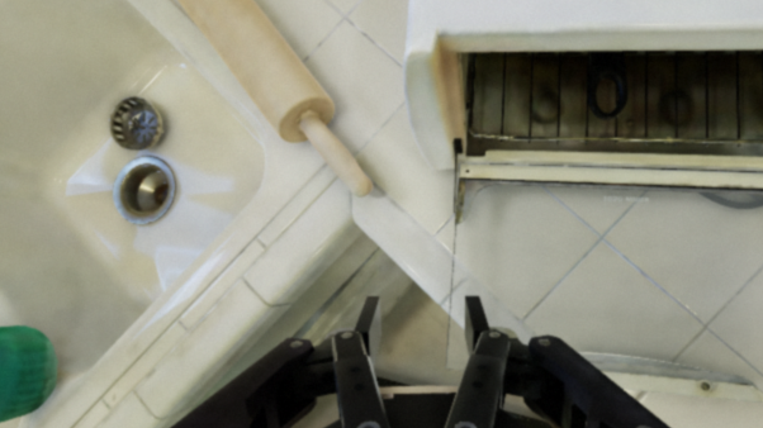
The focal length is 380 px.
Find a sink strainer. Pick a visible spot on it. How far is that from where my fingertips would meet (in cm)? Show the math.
Where the fingertips would meet: at (422, 315), depth ≈ 20.0 cm
Sink strainer: at (143, 133), depth ≈ 63.4 cm
Ahead = object depth − fingertip depth = 63.4 − 20.0 = 43.4 cm
Right of the fingertips ≈ -47.3 cm
Down from the fingertips ≈ -21.9 cm
Distance = √(ahead² + right² + down²) = √(43.4² + (-47.3)² + (-21.9)²) = 67.8 cm
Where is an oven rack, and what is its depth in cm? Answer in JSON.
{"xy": [540, 138], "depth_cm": 28.2}
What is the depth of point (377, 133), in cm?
37.5
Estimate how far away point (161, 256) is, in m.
0.610
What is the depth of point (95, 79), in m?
0.586
